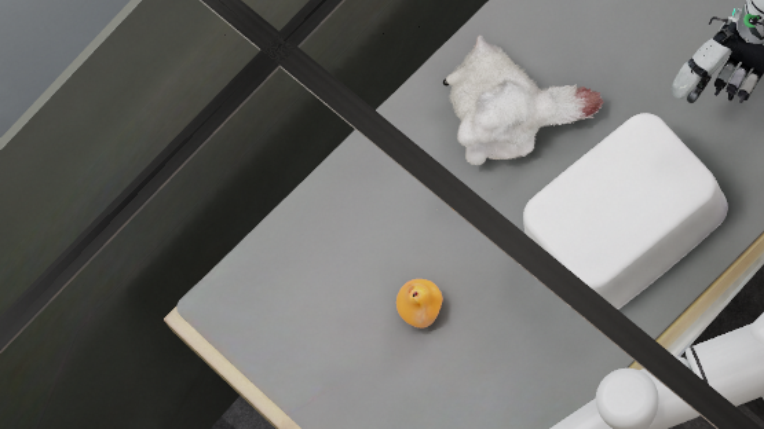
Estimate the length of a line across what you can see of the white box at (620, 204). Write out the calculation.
Real size ≈ 21.4 cm
Edge pixels: (581, 158), (671, 266)
Size in pixels = √((671 - 581)² + (266 - 158)²) = 141 px
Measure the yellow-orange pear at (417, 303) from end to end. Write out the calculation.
Real size ≈ 7.2 cm
Edge pixels: (408, 322), (429, 280)
Size in pixels = √((429 - 408)² + (322 - 280)²) = 47 px
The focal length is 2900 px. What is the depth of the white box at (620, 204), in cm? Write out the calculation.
Depth = focal length × real size / size in pixels = 2900 × 21.4 / 141 = 440.1 cm
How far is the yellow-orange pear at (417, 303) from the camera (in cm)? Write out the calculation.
Depth = focal length × real size / size in pixels = 2900 × 7.2 / 47 = 444.3 cm
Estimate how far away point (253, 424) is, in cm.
525.4
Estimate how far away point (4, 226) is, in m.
4.236
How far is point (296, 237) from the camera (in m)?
4.519
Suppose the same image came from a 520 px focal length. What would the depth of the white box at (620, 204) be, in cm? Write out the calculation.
Depth = focal length × real size / size in pixels = 520 × 21.4 / 141 = 78.9 cm
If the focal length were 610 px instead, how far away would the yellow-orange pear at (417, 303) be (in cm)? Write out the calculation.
Depth = focal length × real size / size in pixels = 610 × 7.2 / 47 = 93.4 cm
